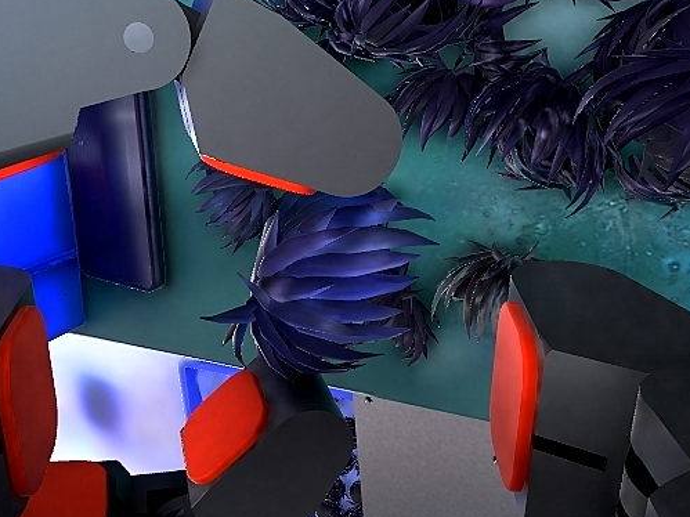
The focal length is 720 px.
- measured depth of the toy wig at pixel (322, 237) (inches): 6.9
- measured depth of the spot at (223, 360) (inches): 18.4
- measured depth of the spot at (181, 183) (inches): 17.4
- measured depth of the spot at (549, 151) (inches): 10.9
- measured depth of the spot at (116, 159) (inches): 17.7
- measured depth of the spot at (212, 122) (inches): 6.2
